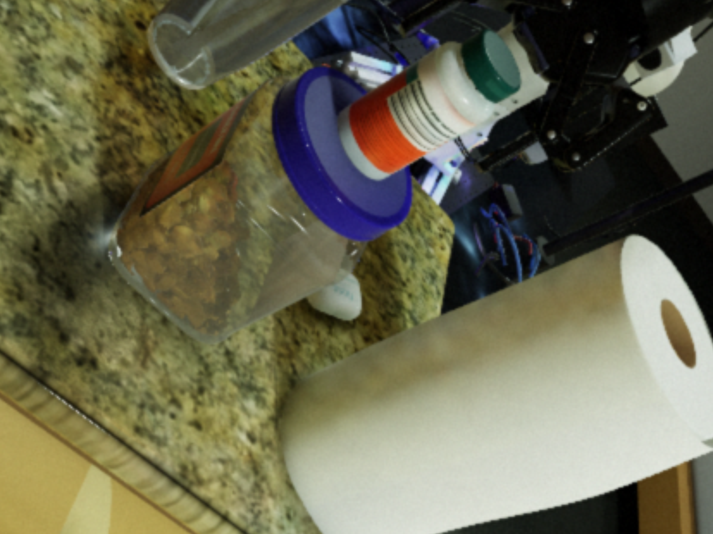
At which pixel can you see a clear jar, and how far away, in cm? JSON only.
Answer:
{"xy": [210, 273], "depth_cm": 59.8}

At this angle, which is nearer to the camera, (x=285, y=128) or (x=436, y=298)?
(x=285, y=128)

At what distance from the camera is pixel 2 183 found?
0.581 m

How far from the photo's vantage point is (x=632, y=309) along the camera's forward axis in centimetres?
53.5

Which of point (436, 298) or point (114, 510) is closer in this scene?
point (114, 510)

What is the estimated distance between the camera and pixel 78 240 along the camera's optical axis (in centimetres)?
61.1

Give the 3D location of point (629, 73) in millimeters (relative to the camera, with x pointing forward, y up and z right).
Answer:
(1234, 251, 355)

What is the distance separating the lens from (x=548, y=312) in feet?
1.855

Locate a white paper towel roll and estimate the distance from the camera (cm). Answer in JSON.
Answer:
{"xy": [553, 407], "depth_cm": 55.7}

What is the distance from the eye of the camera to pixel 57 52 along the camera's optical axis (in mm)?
665

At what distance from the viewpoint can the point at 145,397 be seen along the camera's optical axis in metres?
0.601

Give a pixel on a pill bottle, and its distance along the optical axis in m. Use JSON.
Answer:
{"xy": [436, 81], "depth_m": 0.532}

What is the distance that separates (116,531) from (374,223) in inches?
11.56

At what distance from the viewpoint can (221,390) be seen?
25.90 inches

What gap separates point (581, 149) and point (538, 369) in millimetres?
133

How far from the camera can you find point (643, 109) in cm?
55.3

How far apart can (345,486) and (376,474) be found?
0.030 meters

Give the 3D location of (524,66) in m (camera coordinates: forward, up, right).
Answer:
(1.305, 0.276, 0.231)

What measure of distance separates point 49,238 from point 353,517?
0.289 metres

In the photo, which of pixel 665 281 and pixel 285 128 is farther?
pixel 665 281
